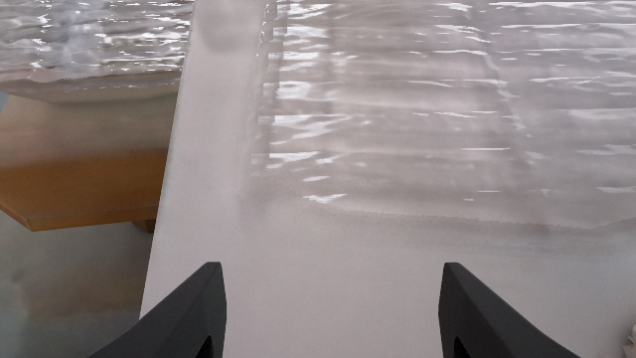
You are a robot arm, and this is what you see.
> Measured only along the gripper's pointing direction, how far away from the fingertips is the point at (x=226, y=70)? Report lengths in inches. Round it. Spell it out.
thirteen inches
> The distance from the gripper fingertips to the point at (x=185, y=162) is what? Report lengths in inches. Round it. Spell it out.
eleven inches
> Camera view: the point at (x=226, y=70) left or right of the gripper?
left
